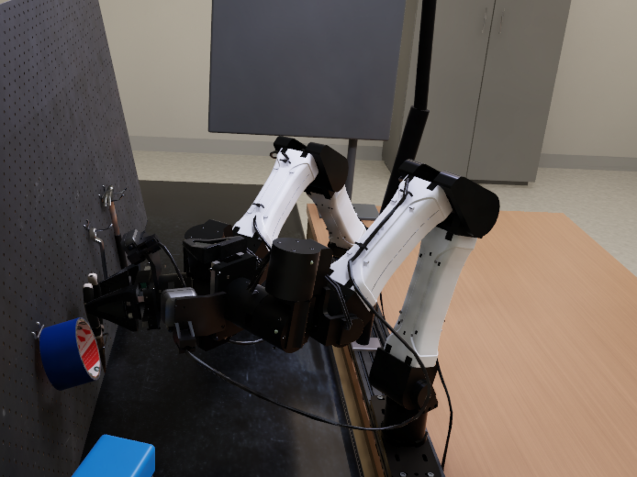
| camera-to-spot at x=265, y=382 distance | 1273 mm. |
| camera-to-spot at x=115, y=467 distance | 756 mm. |
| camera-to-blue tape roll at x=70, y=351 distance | 918 mm. |
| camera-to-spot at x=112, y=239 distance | 1453 mm. |
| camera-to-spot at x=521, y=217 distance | 2191 mm. |
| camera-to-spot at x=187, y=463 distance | 1067 mm. |
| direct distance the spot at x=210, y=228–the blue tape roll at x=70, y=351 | 269 mm. |
